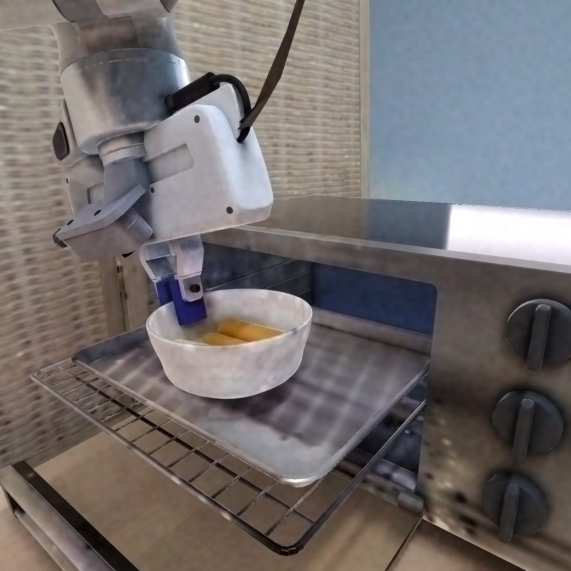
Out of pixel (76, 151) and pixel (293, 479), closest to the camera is pixel (293, 479).
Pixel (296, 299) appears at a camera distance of 13 in.
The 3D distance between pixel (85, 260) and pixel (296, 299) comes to 7 in.
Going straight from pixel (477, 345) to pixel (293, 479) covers 5 in.
